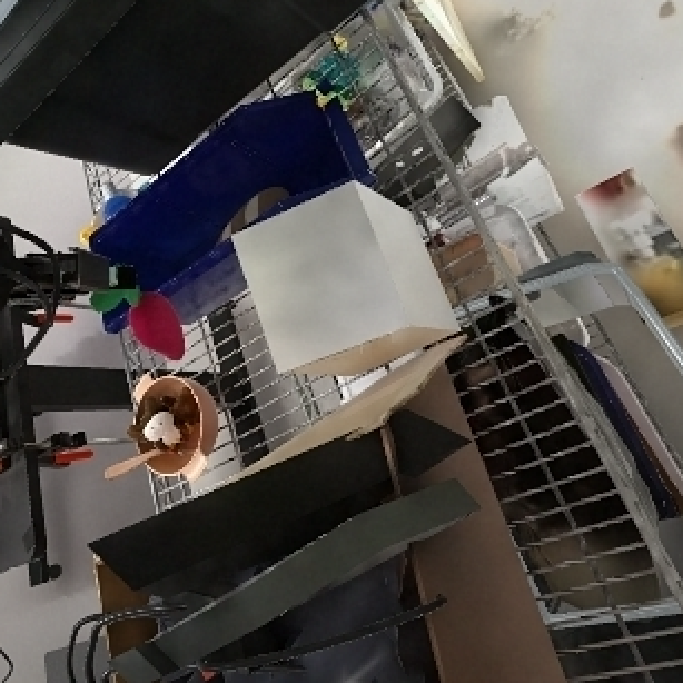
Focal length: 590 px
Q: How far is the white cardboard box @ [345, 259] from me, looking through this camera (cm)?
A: Close to 50.5 centimetres.
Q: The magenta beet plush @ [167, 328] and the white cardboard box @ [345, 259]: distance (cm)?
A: ~18.8 centimetres
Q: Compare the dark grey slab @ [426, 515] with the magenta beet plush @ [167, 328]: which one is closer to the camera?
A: That's the dark grey slab.
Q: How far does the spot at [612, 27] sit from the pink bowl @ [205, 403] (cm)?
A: My estimate is 116.9 centimetres.
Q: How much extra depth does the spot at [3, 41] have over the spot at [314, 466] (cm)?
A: The spot at [3, 41] is 15.1 centimetres farther back.
